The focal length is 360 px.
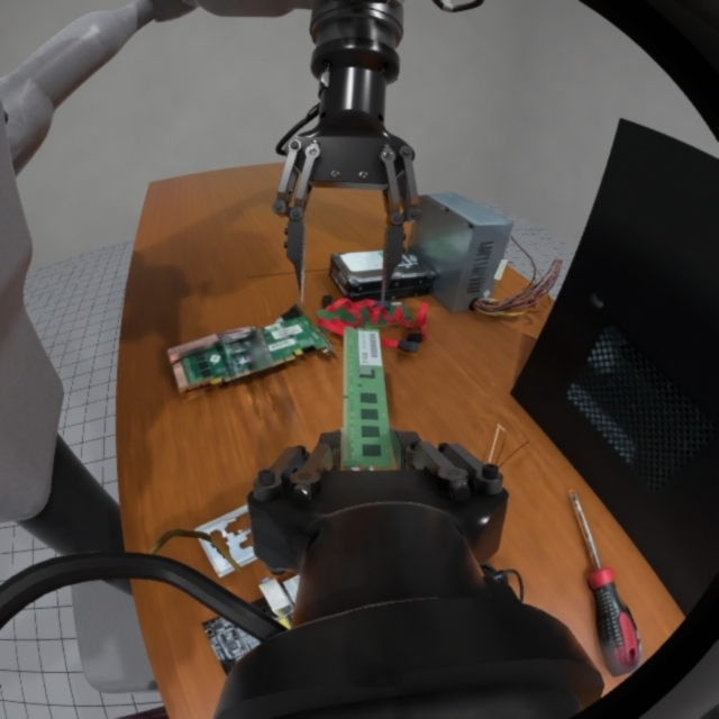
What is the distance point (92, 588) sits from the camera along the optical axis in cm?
57.5

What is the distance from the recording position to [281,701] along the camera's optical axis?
3.0 cm

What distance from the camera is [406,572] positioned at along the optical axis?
0.060m

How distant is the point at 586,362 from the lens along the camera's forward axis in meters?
0.313

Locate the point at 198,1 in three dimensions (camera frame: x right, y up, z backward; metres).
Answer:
(-0.187, 0.416, -0.241)

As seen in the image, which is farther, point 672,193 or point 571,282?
point 571,282

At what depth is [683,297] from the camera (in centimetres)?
20.4

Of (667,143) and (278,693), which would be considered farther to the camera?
(667,143)

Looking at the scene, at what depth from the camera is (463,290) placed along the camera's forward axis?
53.3cm

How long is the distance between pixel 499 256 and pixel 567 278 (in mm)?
216

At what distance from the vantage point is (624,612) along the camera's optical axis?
0.635ft

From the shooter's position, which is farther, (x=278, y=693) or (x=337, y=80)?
(x=337, y=80)

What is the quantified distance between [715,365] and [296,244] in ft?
1.113

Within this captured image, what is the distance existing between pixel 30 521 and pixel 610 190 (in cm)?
67.8

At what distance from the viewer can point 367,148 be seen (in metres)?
0.225

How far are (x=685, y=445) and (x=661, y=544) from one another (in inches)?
4.47

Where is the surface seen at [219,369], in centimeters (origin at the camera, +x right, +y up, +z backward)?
(-16.1, -1.1, -39.4)
